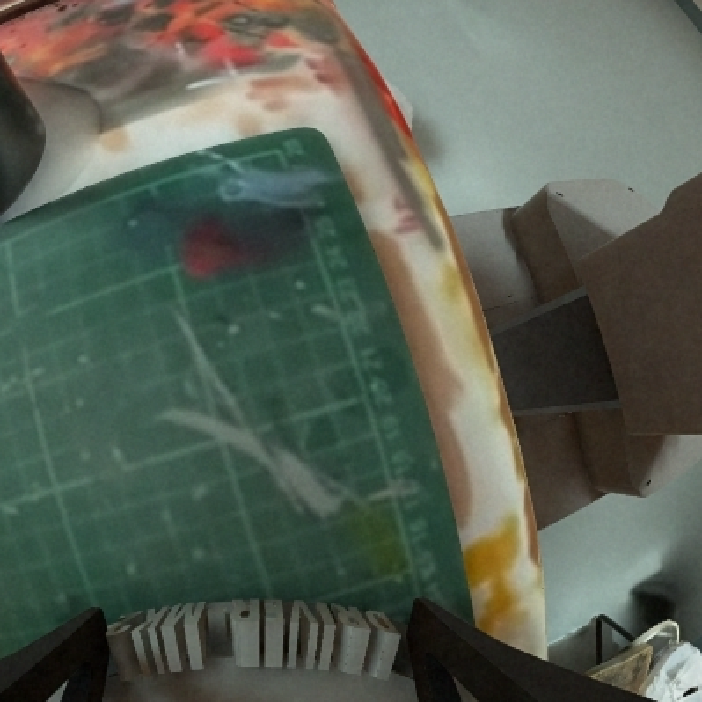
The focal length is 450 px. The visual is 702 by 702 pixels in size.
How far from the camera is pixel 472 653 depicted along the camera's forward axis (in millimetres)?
68

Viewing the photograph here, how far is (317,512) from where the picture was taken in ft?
0.365

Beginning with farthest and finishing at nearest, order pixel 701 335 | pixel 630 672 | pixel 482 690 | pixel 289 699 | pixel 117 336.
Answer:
pixel 630 672 → pixel 701 335 → pixel 117 336 → pixel 289 699 → pixel 482 690

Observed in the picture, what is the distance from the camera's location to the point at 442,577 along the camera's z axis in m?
0.115

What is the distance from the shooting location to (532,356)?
507mm

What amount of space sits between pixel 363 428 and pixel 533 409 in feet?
1.545

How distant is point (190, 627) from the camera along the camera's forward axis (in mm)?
82

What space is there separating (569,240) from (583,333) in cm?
23.4

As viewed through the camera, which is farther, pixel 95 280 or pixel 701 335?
pixel 701 335

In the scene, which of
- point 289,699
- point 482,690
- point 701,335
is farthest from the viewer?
point 701,335

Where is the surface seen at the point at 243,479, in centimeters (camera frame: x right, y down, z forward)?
(-2.7, 3.3, 10.9)

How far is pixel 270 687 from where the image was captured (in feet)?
0.285

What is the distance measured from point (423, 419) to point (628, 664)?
88.8 cm

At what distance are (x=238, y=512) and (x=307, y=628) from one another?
35 millimetres

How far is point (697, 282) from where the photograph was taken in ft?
0.826

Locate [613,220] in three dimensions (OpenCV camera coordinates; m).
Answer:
(0.372, -0.194, 0.547)

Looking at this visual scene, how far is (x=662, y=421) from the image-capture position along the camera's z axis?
1.017ft

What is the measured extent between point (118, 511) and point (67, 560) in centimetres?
2.3

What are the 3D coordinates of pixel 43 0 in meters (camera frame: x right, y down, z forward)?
(-0.124, -0.171, 0.126)

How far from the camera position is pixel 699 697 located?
1.681ft

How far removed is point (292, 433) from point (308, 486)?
1.5 cm

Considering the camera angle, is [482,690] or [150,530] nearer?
[482,690]
